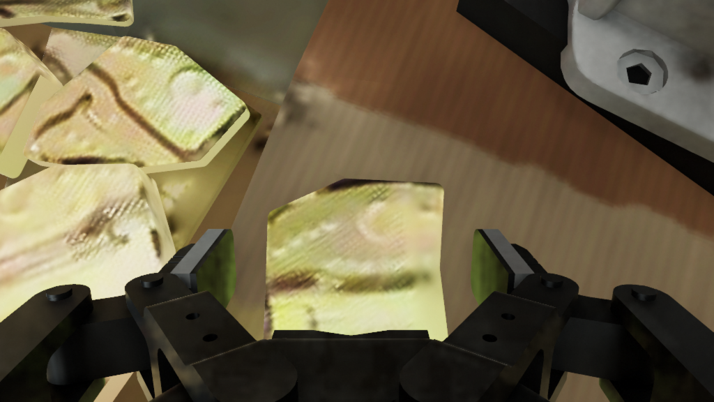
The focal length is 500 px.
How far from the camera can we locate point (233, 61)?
20.6 cm

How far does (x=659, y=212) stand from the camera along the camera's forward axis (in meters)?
0.179

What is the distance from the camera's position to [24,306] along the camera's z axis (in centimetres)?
10.6

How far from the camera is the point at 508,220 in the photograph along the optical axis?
0.589ft

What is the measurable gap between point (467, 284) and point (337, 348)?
0.092 m

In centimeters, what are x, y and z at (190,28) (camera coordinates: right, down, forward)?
(-7.1, -7.3, 21.1)

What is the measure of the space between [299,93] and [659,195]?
14.0cm

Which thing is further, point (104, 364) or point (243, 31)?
point (243, 31)

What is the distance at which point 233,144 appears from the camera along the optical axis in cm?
19.0

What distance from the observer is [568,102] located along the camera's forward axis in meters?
0.192

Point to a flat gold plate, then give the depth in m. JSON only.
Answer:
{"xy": [161, 130], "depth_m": 0.182}

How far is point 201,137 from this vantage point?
18.2 centimetres

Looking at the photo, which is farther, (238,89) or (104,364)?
(238,89)

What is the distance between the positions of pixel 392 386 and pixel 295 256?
90 mm

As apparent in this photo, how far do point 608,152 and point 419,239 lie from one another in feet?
0.268

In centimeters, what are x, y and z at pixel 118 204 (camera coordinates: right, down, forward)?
(-7.9, 0.1, 16.5)

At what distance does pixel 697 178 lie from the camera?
0.584ft

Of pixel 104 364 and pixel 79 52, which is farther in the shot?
pixel 79 52
